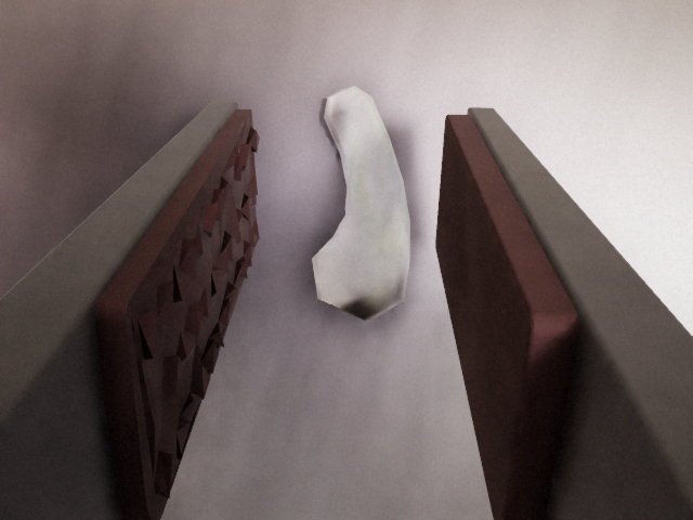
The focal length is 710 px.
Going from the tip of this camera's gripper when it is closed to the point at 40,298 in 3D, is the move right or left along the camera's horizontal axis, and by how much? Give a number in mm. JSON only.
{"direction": "left", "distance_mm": 20}

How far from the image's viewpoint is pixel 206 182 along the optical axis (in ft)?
0.219

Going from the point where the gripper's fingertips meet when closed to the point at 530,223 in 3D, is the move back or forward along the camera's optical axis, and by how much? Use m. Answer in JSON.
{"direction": "back", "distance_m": 0.039}

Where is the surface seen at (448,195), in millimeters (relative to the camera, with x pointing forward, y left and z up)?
(87, -13, 8)

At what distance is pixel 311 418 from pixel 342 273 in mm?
28

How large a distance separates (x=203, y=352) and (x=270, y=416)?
6.0 centimetres

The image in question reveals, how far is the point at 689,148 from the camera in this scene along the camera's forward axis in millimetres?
120

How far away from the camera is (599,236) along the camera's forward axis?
5.4 cm

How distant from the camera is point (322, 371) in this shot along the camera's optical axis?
0.124m

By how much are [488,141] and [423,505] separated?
0.240ft

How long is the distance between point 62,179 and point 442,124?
6.6 centimetres

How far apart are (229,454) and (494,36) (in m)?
0.086

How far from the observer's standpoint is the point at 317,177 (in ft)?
0.399

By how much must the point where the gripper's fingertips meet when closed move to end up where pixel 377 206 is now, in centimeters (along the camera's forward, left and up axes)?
(2.1, -0.5, -0.2)

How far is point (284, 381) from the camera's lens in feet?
0.406

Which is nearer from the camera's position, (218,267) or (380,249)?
(218,267)

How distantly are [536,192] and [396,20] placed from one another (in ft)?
0.219

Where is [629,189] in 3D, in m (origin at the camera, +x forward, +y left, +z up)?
(0.121, -0.048, 0.012)

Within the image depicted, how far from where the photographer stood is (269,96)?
0.121 meters

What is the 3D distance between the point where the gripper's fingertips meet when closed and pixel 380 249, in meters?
0.022

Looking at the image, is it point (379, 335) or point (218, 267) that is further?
point (379, 335)

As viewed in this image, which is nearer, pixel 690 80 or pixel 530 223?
pixel 530 223

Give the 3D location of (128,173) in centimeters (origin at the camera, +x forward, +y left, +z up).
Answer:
(12.2, 3.8, 1.5)

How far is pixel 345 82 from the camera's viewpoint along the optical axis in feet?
0.395

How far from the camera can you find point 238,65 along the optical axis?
0.396 ft
